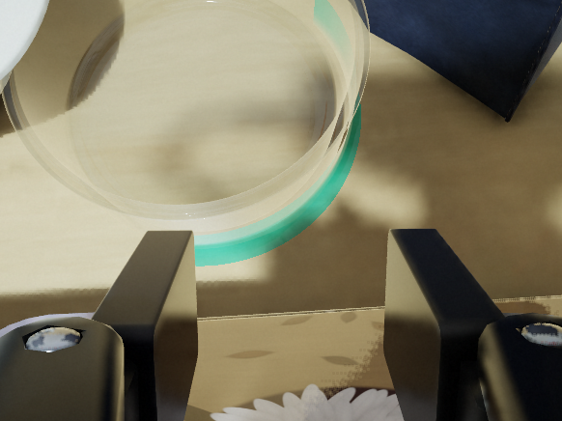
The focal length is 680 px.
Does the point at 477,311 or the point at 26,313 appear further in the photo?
the point at 26,313

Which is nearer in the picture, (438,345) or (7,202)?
(438,345)

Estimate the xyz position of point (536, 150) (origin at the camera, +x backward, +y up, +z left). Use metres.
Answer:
(-0.329, 0.029, -0.124)

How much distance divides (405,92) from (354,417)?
0.224 metres

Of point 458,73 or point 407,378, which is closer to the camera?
point 407,378

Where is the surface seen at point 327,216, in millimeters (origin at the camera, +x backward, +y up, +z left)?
(-321, -3, -22)

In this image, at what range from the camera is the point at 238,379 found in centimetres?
16.6

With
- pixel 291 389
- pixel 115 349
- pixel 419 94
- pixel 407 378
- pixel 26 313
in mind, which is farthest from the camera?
pixel 419 94

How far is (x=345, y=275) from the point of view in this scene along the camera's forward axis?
0.313m

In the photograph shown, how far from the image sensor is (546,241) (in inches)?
12.43

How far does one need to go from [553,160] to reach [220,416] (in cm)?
24.0

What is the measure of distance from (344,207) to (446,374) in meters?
0.255

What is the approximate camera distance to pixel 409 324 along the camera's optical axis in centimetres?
8.5

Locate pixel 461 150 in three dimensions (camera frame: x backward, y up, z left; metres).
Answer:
(-0.329, 0.029, -0.088)

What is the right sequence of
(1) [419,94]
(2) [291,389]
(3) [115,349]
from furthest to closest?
(1) [419,94] > (2) [291,389] > (3) [115,349]

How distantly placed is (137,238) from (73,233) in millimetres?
31

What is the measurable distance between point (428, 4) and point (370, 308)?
0.163m

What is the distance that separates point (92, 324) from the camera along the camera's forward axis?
0.062 meters

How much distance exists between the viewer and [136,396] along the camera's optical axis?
0.222ft

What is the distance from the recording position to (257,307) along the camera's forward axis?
1.014ft

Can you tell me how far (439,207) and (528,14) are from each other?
0.095m

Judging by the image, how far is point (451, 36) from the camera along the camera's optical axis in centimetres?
31.1

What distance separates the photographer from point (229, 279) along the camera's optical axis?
313 millimetres
